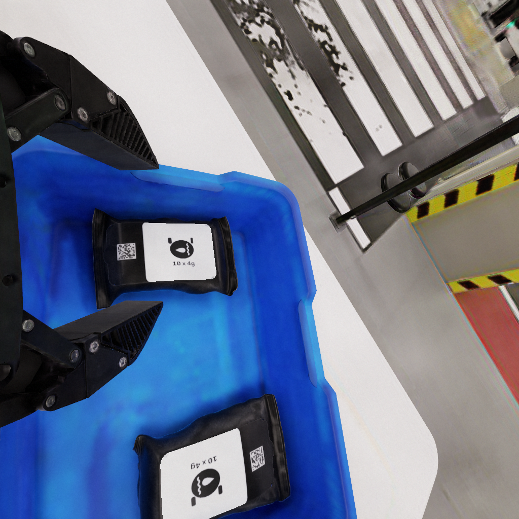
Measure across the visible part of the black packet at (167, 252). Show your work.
Physical span ≈ 12.8 cm
Edges: (93, 259), (233, 247)
Span in the image = √((233 - 93)² + (259 - 247)²) = 141 px
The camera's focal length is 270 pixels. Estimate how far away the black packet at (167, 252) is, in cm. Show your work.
Depth = focal length × physical span / span in the image = 270 × 12.8 / 141 = 24.5 cm
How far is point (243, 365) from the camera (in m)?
0.28
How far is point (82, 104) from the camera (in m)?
0.11
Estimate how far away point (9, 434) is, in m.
0.16
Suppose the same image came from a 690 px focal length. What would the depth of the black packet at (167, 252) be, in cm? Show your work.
Depth = focal length × physical span / span in the image = 690 × 12.8 / 141 = 62.6 cm
